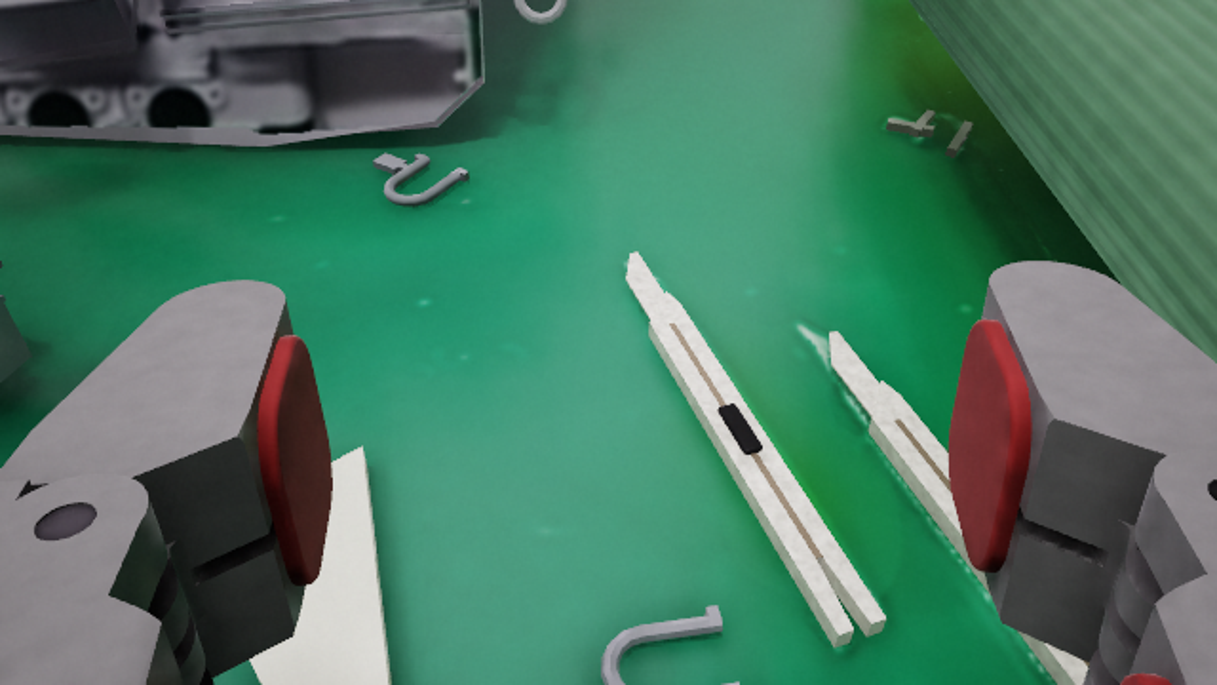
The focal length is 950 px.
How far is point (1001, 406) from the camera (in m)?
0.12
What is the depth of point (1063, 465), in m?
0.11
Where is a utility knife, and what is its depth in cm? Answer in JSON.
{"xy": [689, 356], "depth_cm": 31.3}
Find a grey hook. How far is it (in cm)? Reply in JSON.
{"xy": [668, 632], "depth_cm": 24.0}
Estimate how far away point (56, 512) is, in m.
0.10
